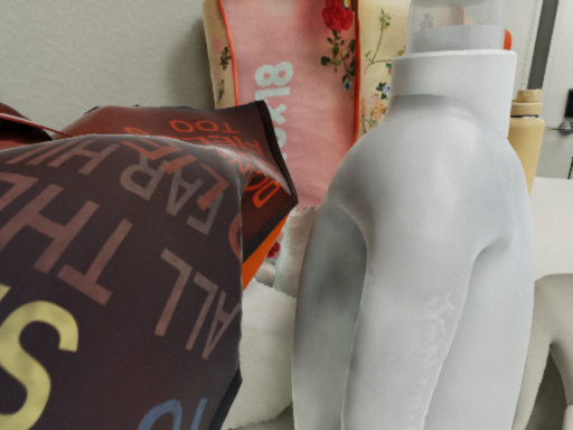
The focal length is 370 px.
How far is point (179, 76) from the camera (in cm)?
56.2
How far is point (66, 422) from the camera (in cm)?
9.3
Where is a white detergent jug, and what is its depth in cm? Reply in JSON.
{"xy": [451, 245], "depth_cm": 12.0}
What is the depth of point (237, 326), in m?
0.167
